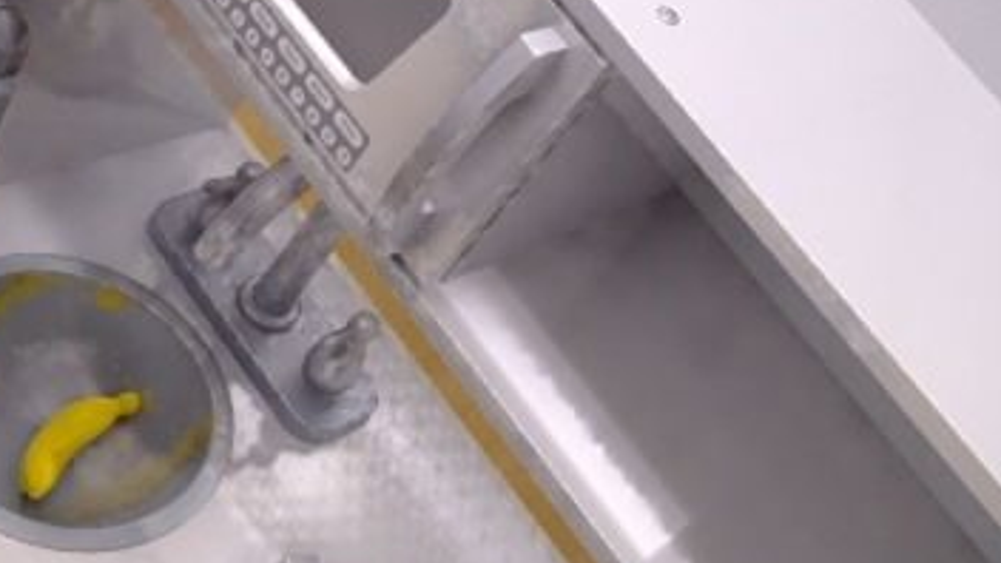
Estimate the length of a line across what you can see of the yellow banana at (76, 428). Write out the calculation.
Actual size ≈ 6.0 cm
Opposite edges: (20, 482), (110, 398)
Size in pixels = sqrt((110 - 20)^2 + (482 - 398)^2) = 123 px
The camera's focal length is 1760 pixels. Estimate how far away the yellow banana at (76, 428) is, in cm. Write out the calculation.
Distance from the camera = focal length * actual size / size in pixels = 1760 * 6.0 / 123 = 85.9 cm
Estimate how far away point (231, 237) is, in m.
0.75
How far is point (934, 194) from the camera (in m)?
0.64
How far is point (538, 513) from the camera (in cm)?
154.1
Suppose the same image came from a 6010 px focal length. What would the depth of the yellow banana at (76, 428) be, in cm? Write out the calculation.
Distance from the camera = focal length * actual size / size in pixels = 6010 * 6.0 / 123 = 293.2 cm
